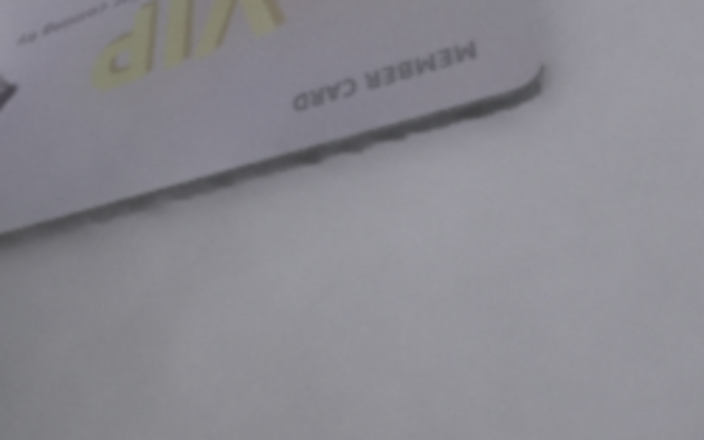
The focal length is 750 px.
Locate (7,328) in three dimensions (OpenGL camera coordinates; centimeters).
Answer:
(-3.8, -1.2, -7.9)

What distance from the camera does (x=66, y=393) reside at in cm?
7.2

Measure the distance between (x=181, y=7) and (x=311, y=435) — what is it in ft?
0.181

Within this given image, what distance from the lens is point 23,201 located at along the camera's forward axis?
3.32 inches

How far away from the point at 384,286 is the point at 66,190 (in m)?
0.040

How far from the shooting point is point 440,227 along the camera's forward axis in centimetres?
6.7

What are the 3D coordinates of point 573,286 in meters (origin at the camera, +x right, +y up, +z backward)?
(0.016, -0.005, -0.061)

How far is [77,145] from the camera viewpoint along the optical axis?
0.085 meters

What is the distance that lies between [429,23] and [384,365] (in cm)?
3.3

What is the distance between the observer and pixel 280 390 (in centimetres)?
6.5

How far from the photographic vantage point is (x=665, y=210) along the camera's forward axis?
62mm

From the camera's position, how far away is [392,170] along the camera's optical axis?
2.82 inches

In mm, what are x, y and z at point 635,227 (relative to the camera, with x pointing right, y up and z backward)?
(21, 0, -62)

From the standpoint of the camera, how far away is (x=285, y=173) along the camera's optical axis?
0.248 ft

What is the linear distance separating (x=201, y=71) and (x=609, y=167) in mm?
44

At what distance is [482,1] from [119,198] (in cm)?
4.2

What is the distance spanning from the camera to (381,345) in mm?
64

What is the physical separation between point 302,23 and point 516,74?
0.025m
